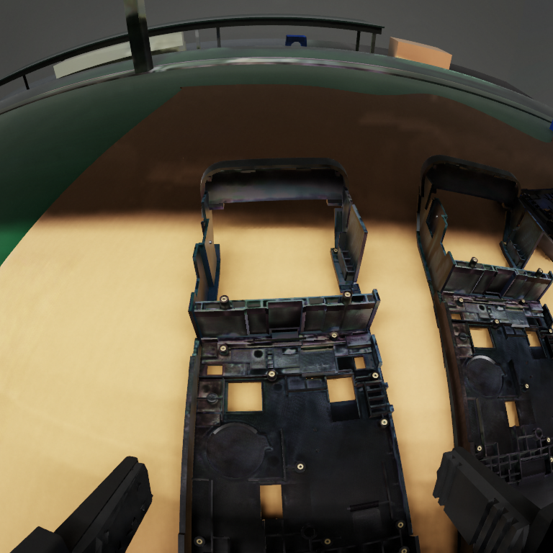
> Tell me the sideways offset of the black plastic housing @ [340, 492] relative to the end effector. I need it in inches.
right: 0.6
> How far does the black plastic housing @ [340, 492] lie from the point of view of this shot? I need it in inches. Digits only.
3.3
> On which side, left or right, of the fingers is the spot at [206, 119]?
left
> From the jaws, how far left or right is the spot at [402, 243]? I need it in inches.
right: 2.8
> Give the depth of the spot at [206, 119] relative to the camera. I need it in inches. Digits only.
12.6
> What up/down adjustment of the end effector, in its own frame, centers it on the black plastic housing @ [340, 492]? I need it in inches.
down: 0.6
> Estimate how much forward motion is left before the fingertips draw even with the spot at [402, 243]. I need it in inches. Digits only.
4.3
